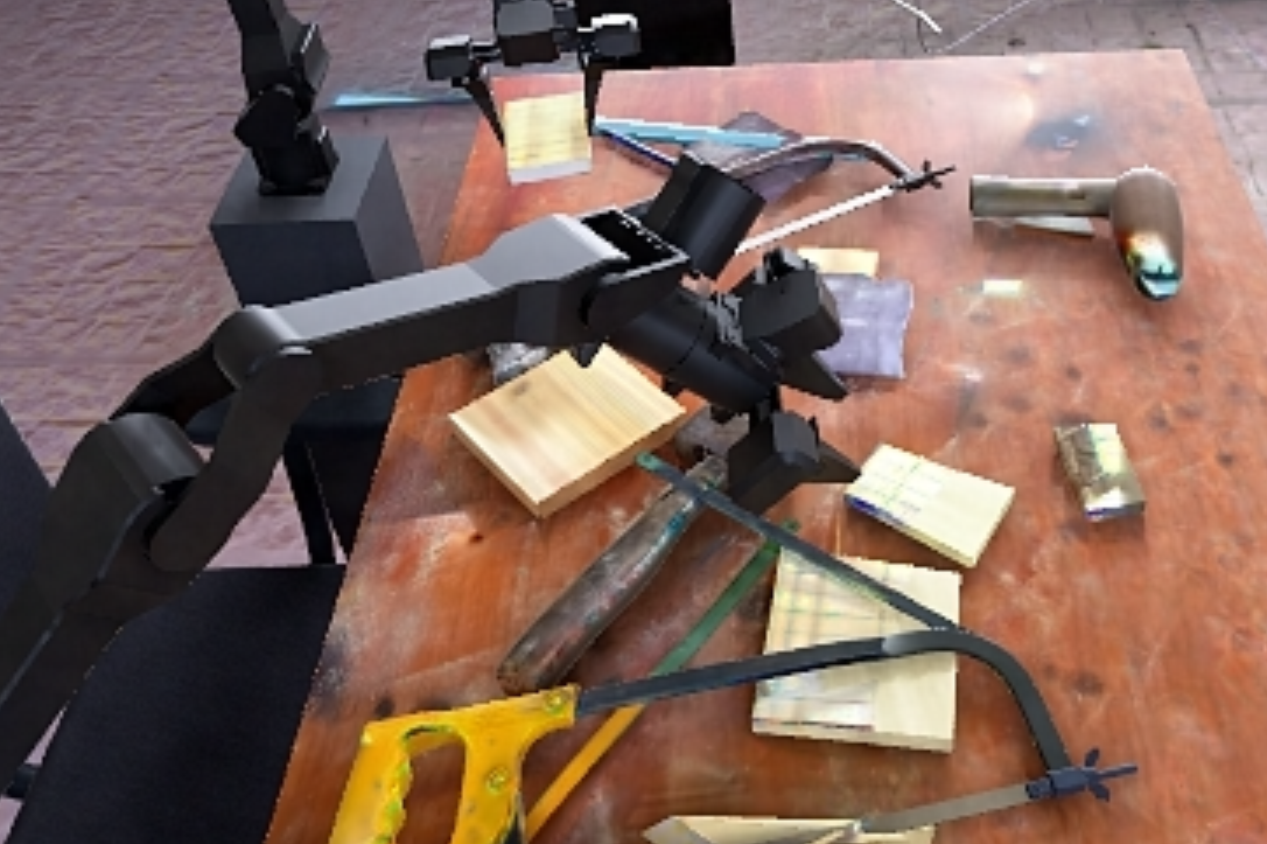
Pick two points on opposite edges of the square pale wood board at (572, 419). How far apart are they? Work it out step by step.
Actual span ≈ 13.9 cm
Edges: (490, 471), (643, 375)
Apparent span = √((643 - 490)² + (471 - 375)²) = 181 px
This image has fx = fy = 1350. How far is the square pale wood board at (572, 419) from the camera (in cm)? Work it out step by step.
Depth = focal length × actual span / apparent span = 1350 × 13.9 / 181 = 103.7 cm
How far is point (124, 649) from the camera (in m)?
1.37
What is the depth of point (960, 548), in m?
0.92
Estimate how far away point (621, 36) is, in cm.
117.9
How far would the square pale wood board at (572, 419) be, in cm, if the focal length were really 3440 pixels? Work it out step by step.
Depth = focal length × actual span / apparent span = 3440 × 13.9 / 181 = 264.2 cm
